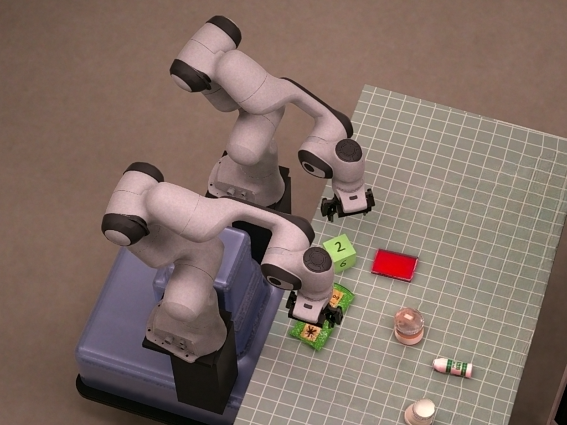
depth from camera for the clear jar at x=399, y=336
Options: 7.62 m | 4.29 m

4.29 m

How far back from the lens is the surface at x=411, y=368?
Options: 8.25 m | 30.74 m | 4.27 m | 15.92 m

4.27 m

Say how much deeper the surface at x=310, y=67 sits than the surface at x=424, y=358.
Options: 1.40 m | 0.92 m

1.40 m

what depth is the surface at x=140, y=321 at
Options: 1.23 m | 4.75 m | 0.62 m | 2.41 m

4.75 m

